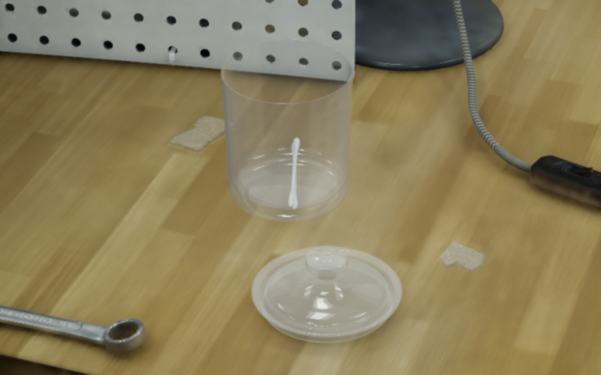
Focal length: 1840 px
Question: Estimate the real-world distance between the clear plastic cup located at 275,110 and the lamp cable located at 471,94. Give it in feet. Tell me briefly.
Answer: ~0.7 ft

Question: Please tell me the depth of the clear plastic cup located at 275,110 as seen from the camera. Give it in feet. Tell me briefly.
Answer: About 3.8 ft.

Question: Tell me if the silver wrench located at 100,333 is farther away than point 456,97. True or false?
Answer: False.

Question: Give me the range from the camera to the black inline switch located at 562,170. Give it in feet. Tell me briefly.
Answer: The depth is 4.1 ft.

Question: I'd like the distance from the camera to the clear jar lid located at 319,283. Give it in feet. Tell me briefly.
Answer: Roughly 3.7 ft from the viewpoint.

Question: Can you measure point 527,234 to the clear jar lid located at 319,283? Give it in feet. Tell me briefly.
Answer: Looks like 0.5 ft.

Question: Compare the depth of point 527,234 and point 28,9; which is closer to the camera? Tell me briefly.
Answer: Pretty sure it's point 527,234.

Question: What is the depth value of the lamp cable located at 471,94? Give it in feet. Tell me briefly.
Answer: About 4.3 ft from the camera.

